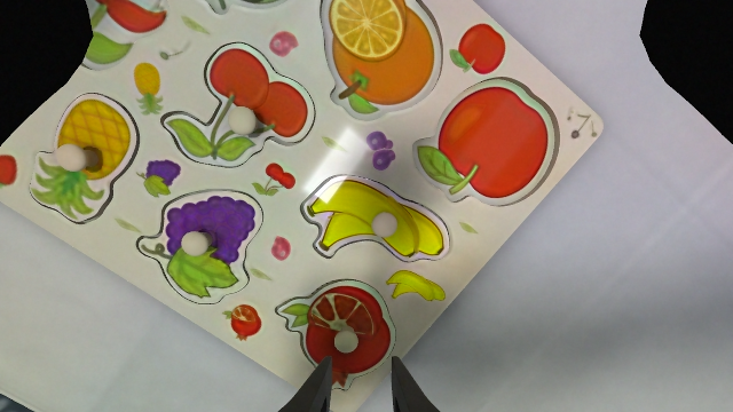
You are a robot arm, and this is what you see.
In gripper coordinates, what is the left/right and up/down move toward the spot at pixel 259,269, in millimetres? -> Left: 57 millimetres, then up: 36 millimetres
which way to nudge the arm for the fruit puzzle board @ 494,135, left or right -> Right
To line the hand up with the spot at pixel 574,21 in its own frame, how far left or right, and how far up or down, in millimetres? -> Right: 106 millimetres, then up: 164 millimetres
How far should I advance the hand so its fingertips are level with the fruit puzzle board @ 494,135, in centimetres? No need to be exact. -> About 3 centimetres
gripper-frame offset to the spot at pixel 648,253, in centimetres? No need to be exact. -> Right: 17 centimetres, then up: 4 centimetres, then forward: 4 centimetres
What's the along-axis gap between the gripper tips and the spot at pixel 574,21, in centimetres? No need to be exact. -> About 4 centimetres
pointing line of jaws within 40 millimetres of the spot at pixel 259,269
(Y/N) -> N
